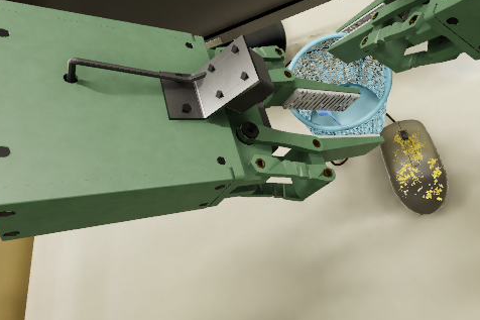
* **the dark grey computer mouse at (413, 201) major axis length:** 11.5 centimeters
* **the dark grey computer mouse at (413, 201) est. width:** 6.0 centimeters
